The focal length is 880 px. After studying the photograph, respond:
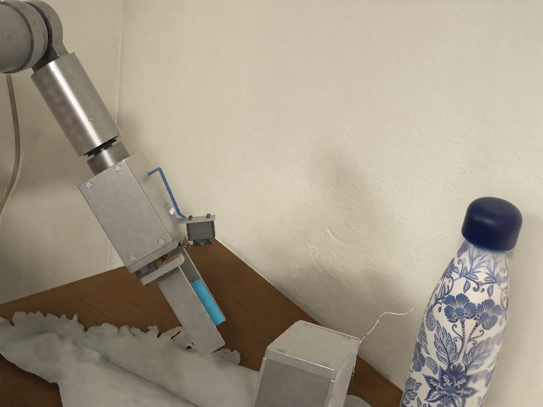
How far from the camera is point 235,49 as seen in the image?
1.038 meters

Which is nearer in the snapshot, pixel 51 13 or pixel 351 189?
pixel 51 13

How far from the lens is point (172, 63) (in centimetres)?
114.7

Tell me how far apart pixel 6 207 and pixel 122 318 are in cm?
34.8

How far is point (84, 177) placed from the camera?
130.2 cm

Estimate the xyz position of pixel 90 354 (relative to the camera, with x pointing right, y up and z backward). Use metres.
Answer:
(-0.179, -0.149, -0.871)

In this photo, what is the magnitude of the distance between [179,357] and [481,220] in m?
0.348

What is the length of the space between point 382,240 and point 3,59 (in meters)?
0.426

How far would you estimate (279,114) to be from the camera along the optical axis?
3.289ft

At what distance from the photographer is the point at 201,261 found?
43.35 inches

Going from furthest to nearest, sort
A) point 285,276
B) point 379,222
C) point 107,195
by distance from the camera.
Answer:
point 285,276
point 379,222
point 107,195

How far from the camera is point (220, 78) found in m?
1.074

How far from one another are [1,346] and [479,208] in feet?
1.650

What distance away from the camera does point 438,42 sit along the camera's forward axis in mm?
806

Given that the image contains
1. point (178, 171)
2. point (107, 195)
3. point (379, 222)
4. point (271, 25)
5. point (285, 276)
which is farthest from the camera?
point (178, 171)

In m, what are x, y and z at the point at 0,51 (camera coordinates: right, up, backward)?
(-0.208, 0.117, -0.677)

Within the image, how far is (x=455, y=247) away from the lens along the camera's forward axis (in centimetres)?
84.3

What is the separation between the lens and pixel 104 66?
123.6 centimetres

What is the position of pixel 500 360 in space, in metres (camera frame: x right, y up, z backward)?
(0.216, -0.148, -0.831)

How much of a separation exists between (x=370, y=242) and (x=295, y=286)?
150 mm

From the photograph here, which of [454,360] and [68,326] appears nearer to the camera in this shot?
[454,360]

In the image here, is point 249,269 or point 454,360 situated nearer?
point 454,360

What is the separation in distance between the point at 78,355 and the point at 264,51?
392 mm
